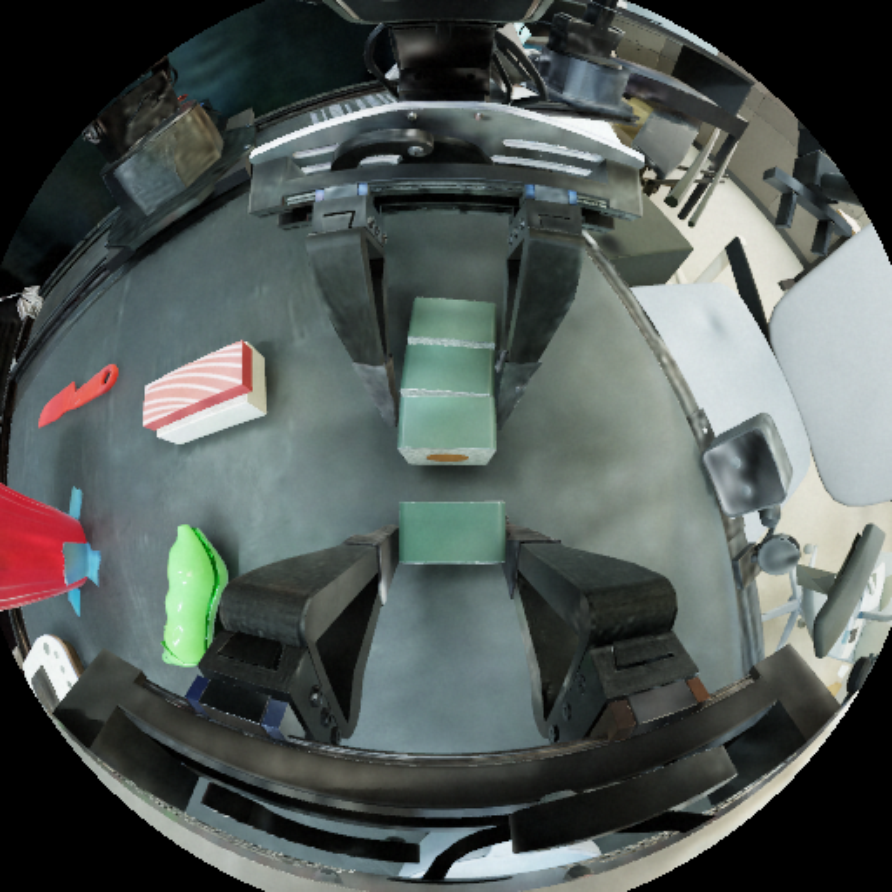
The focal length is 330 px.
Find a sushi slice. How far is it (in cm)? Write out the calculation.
Position in the image: (446, 417)
Opposite edges: (399, 430), (496, 430)
Apparent size = 496 − 399 = 97 px
True size ≈ 3.7 cm
Distance = focal length × true size / apparent size = 330 × 3.7 / 97 = 12.6 cm
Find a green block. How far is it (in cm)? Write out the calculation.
Position in the image: (446, 525)
Opposite edges: (399, 533), (504, 533)
Apparent size = 504 − 399 = 105 px
True size ≈ 3.6 cm
Distance = focal length × true size / apparent size = 330 × 3.6 / 105 = 11.3 cm
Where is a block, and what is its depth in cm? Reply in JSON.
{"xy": [202, 424], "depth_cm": 14.7}
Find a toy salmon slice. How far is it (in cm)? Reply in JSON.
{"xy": [204, 373], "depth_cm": 13.5}
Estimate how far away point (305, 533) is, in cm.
15.1
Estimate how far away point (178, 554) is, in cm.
11.6
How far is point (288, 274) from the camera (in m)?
0.19
